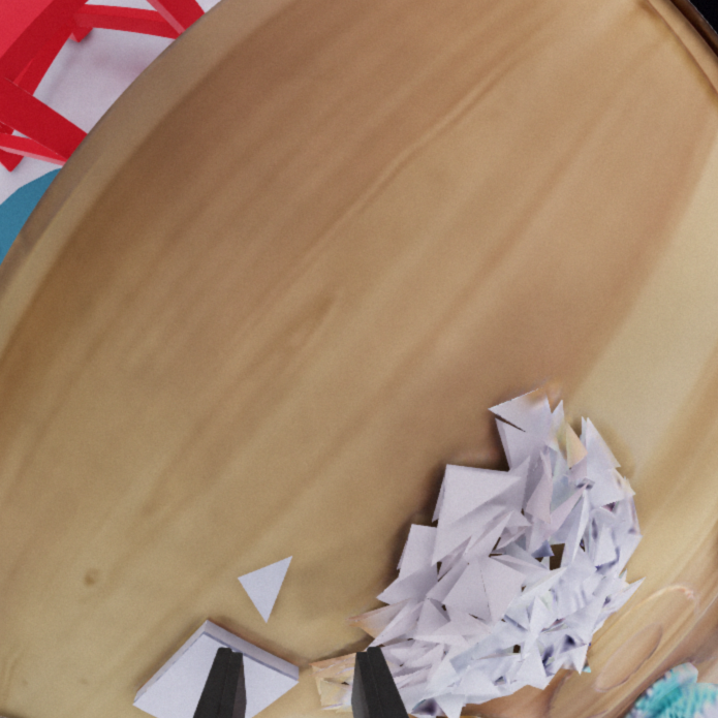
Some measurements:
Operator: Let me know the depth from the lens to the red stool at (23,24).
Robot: Close to 11.1in.
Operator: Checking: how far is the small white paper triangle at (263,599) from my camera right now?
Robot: I'd estimate 4.7in.
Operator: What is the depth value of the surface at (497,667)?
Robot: Roughly 5.0in.
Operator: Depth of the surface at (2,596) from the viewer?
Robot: I'd say 4.1in.
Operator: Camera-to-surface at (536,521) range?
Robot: The camera is 4.7in from the surface at (536,521).
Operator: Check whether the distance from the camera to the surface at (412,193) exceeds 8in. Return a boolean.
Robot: false
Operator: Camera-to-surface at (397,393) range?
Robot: About 4.7in.
